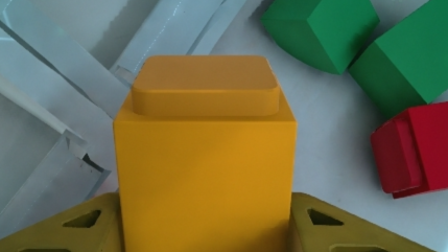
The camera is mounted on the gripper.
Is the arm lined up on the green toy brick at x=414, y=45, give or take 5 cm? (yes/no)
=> No
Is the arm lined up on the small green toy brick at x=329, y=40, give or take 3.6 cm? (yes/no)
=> No
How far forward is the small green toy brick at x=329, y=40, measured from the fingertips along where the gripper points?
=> 9.8 cm
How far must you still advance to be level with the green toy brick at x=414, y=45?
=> 8.9 cm
